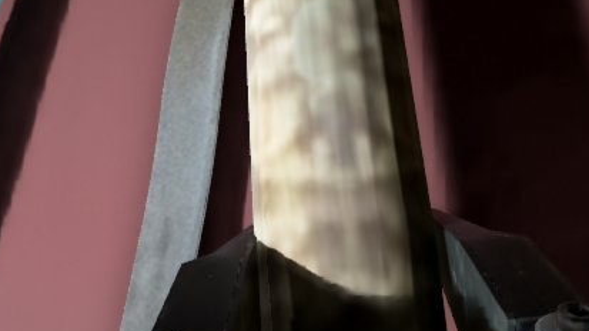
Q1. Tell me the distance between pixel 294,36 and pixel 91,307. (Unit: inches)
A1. approximately 4.4 inches

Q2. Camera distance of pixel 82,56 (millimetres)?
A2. approximately 220 millimetres

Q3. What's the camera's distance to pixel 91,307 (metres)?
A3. approximately 0.175 metres

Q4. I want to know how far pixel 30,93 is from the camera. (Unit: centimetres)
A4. approximately 21.4 centimetres

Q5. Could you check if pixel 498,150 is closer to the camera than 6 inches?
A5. nope

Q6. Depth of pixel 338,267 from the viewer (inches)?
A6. approximately 4.0 inches

